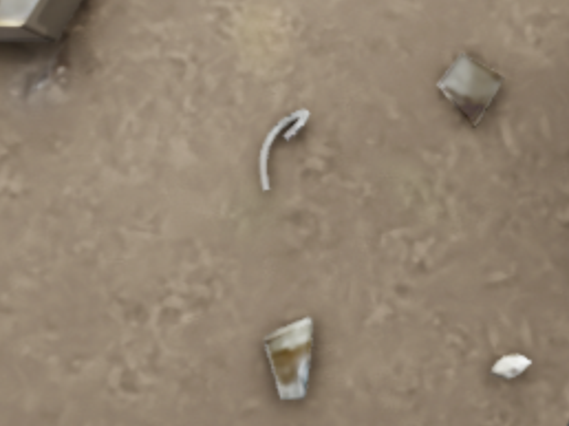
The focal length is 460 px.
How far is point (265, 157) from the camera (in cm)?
39.4
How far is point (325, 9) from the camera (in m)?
0.414
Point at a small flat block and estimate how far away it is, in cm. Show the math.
Pixel: (466, 93)
Opposite edges: (443, 75), (489, 102)
Size in the image = sqrt((489 - 443)^2 + (102 - 75)^2) = 53 px
Actual size ≈ 4.6 cm
Distance = focal length * actual size / size in the image = 460 * 4.6 / 53 = 39.9 cm
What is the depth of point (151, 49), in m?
0.407
